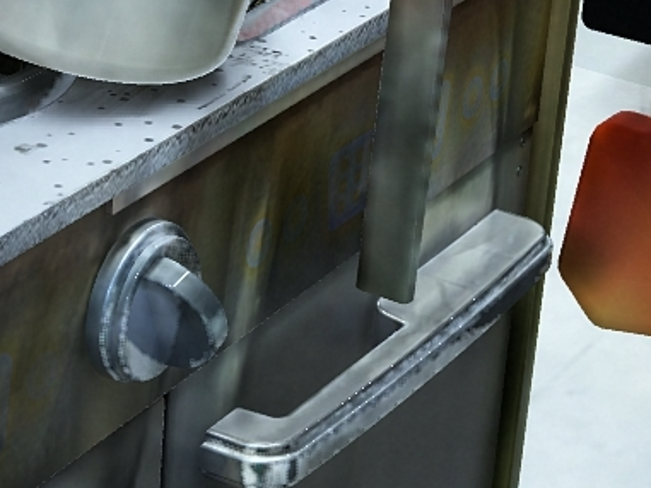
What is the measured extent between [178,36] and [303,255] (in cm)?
14.4

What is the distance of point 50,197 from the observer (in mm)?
790

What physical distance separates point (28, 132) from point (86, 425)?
0.319 ft

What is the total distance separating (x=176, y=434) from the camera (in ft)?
2.994

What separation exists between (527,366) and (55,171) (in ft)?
1.401

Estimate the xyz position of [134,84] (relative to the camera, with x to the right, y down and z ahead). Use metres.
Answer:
(-0.064, -0.054, 0.877)

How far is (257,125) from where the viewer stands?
35.13 inches

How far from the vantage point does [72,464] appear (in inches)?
33.48

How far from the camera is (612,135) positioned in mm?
694

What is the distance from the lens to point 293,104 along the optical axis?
0.913m

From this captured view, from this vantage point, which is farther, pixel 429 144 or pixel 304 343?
pixel 304 343

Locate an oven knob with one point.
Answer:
[170, 294]

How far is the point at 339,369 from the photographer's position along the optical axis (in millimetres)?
1023

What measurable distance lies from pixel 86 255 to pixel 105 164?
0.029 meters

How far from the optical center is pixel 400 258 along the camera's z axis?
2.475 ft

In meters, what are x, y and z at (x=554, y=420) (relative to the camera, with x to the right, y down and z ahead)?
(0.164, 0.127, 1.862)

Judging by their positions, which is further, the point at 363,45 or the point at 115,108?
the point at 363,45
